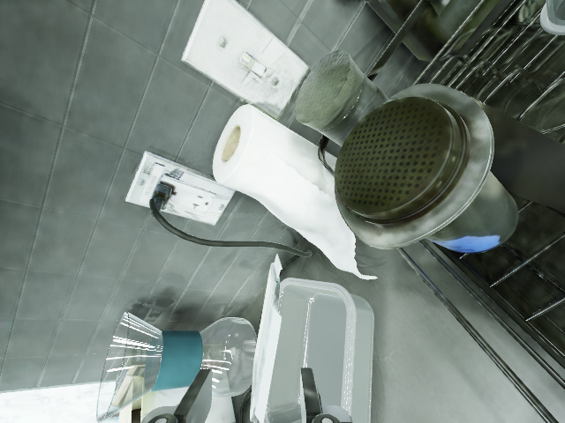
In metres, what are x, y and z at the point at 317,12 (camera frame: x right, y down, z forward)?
(0.034, -0.194, 0.240)

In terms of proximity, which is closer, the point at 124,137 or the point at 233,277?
the point at 124,137

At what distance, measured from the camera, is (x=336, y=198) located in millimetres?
168

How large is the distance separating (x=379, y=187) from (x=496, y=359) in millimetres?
98

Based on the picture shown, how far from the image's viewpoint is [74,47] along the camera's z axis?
0.648ft

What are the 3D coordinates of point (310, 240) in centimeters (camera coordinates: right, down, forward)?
(3.5, 3.6, 30.7)

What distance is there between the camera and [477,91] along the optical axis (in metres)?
0.25

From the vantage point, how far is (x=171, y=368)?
1.169ft

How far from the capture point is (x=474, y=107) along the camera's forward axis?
0.12 metres

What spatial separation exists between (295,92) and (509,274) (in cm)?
25.1

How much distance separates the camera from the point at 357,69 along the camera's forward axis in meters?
0.17

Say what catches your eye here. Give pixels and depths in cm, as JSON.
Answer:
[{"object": "container lid", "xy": [259, 401], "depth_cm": 28.3}, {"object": "glass coffee dripper", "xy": [231, 343], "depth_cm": 41.0}, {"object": "white paper towel roll", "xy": [272, 170], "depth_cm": 22.7}]

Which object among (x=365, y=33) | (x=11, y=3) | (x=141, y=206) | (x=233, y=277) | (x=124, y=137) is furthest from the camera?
(x=233, y=277)

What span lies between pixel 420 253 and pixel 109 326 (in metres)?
0.47

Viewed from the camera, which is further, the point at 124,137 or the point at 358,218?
the point at 124,137

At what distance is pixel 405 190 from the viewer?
0.12 meters

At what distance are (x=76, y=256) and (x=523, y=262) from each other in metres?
0.45

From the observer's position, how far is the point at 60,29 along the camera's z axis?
0.19 meters
